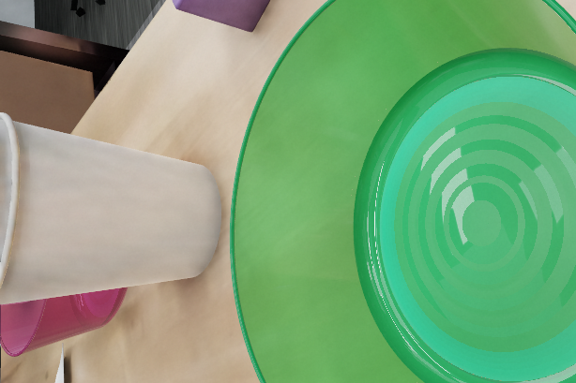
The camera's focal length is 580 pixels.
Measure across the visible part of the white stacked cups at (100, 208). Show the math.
Actual span ≈ 8.8 cm
Opposite edges: (9, 208), (221, 208)
Apparent span = 221 − 9 = 212 px
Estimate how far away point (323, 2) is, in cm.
23.3
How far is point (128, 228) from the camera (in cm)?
23.4
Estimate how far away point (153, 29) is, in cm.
35.1
